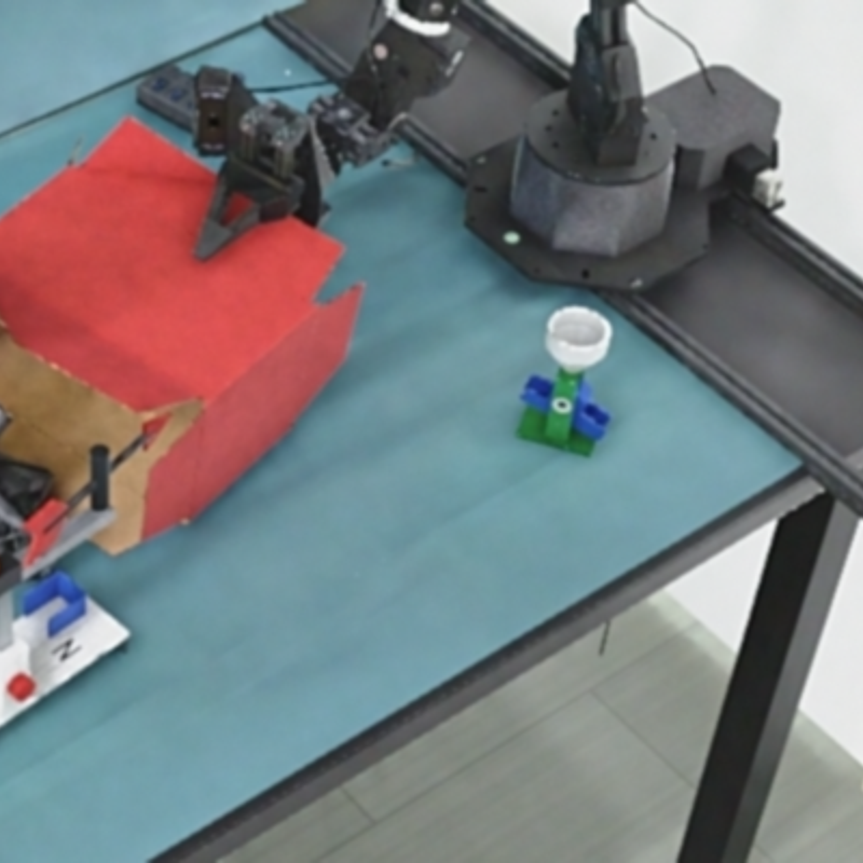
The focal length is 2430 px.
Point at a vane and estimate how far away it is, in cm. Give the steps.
Pixel: (44, 533)
Edge pixels: (23, 566), (151, 418)
Span in pixels = sqrt((151 - 23)**2 + (566 - 418)**2) = 196 px
Physical span ~ 13.5 cm
Depth = focal length * physical span / span in pixels = 2430 * 13.5 / 196 = 167.4 cm
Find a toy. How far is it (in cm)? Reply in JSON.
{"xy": [568, 428], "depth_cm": 186.6}
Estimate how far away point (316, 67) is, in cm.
220.9
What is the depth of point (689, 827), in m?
2.412
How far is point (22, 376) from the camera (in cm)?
190.5
